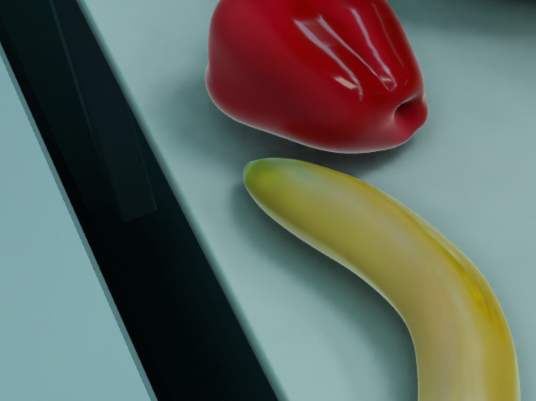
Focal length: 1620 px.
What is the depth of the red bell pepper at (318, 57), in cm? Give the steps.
Real span ≈ 8.9 cm
Opposite edges: (207, 49), (419, 65)
Span in pixels = √((419 − 207)² + (65 − 49)²) = 213 px
Depth = focal length × real span ÷ span in pixels = 1620 × 8.9 ÷ 213 = 67.7 cm
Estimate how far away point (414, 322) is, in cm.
60.1
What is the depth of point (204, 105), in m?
0.729
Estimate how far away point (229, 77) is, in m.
0.676
